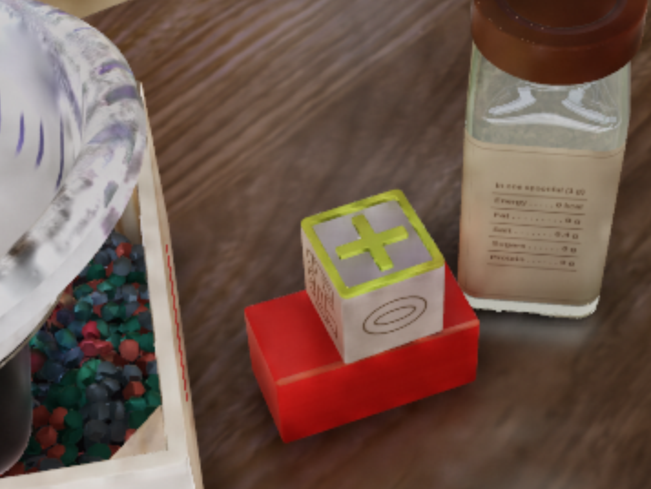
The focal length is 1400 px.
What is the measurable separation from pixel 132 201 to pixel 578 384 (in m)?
0.142

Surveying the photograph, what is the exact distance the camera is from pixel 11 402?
35.3 cm

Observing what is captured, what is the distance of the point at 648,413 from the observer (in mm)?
397

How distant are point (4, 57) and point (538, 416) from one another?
0.176 m

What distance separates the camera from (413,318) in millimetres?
373

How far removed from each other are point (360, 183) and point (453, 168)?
0.031 metres

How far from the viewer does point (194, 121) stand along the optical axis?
484mm

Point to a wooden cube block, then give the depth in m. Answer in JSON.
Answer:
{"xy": [363, 300], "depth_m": 0.359}

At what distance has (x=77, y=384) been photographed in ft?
1.307

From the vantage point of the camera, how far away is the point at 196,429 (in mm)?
401

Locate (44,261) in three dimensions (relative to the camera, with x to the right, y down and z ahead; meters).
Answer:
(-0.059, 0.004, 0.300)

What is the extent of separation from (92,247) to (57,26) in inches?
3.06

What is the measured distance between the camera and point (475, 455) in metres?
0.391

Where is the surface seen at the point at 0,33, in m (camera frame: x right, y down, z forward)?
(-0.084, -0.055, 0.374)

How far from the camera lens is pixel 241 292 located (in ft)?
1.421
